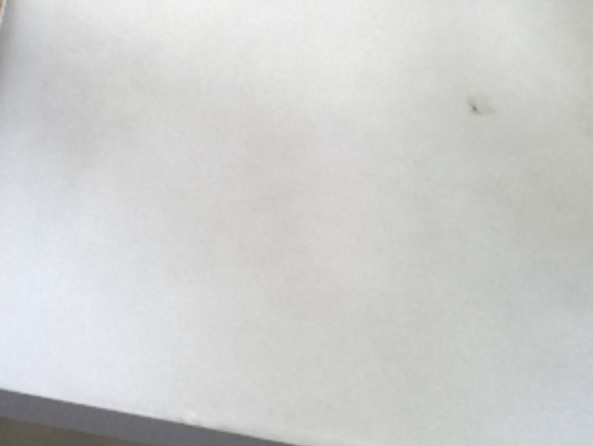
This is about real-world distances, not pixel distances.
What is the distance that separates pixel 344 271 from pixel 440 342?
61mm

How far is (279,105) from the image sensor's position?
2.124 ft

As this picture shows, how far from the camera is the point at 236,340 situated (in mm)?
520

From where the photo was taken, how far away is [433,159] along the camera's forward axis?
2.143 ft

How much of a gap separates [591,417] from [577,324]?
59mm

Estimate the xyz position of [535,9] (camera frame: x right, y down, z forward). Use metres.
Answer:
(0.175, -0.160, 0.798)

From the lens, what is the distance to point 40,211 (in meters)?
0.536

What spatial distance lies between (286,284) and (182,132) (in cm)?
11.9

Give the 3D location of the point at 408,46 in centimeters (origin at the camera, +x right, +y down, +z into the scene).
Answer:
(7.6, -12.2, 72.5)

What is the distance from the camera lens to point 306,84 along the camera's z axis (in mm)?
668

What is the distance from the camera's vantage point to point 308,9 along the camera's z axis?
2.373ft

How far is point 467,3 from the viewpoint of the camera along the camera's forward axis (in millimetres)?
780

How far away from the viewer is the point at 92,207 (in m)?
0.548

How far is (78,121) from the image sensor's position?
588mm

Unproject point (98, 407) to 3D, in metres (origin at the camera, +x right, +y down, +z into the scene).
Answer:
(-0.092, 0.086, 0.472)
